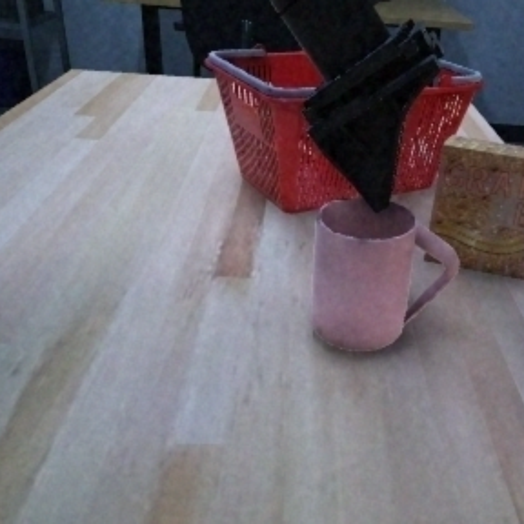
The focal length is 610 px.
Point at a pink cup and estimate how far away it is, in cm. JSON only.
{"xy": [357, 268], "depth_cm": 43.3}
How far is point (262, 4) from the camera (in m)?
1.921
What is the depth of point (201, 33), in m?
2.027
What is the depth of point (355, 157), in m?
0.448
